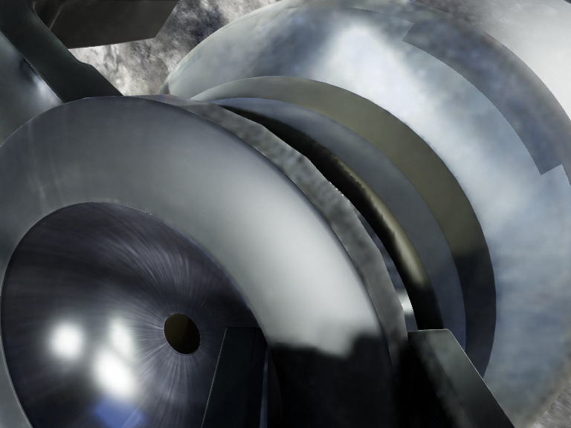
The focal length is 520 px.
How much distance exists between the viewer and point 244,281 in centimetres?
7.2

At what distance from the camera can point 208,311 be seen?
0.096 meters

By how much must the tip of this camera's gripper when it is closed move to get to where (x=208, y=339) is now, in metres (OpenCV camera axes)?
(-0.023, -0.003, 0.014)

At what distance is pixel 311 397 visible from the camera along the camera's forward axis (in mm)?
72

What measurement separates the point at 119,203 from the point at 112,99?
0.051 ft

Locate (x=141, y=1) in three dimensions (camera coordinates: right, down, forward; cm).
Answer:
(-5.6, -8.2, 20.0)

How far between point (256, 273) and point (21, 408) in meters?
0.063

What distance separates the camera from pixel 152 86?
0.303 m

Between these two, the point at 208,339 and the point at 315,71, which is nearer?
the point at 208,339

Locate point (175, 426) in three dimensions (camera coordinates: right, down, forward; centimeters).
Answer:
(-2.2, 4.2, 10.2)

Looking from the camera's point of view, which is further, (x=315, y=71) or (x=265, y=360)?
(x=315, y=71)

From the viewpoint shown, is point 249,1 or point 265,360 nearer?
point 265,360

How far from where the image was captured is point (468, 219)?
4.41 inches

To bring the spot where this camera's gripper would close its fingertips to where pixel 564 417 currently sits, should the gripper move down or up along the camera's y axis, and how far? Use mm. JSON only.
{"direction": "down", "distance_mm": 69}

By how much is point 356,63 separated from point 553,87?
0.431 ft

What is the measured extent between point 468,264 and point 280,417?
53 mm

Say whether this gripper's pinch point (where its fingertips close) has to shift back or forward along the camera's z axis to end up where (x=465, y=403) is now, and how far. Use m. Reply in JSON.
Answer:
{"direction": "back", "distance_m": 0.024}

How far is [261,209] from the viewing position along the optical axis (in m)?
0.070

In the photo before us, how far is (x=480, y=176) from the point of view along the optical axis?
0.396 ft

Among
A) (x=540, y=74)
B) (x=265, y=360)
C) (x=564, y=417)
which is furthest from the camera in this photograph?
(x=564, y=417)

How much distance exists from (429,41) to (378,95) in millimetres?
22

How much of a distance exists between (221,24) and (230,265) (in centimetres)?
23.2

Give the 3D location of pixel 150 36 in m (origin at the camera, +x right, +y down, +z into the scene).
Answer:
(-0.061, -0.080, 0.233)

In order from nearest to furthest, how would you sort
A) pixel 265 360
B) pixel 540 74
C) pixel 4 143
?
pixel 265 360, pixel 4 143, pixel 540 74

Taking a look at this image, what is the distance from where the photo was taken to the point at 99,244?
96 millimetres

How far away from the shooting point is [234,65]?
14.3 cm

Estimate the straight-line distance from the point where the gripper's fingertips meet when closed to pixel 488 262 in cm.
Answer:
5.0
